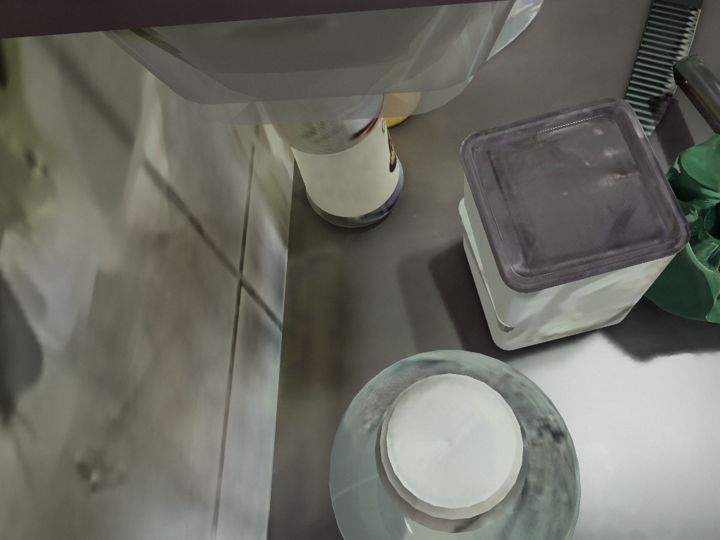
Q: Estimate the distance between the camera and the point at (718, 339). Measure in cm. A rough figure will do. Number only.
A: 47
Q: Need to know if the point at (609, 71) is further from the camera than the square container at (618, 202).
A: Yes.
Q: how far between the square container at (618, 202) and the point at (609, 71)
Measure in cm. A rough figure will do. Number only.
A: 24
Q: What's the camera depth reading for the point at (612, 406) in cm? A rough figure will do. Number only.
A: 46
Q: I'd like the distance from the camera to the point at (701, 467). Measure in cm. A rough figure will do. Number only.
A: 44
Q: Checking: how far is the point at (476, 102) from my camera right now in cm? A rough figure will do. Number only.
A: 57
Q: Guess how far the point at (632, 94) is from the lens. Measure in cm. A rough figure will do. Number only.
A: 55
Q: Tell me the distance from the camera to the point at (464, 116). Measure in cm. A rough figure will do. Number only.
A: 57
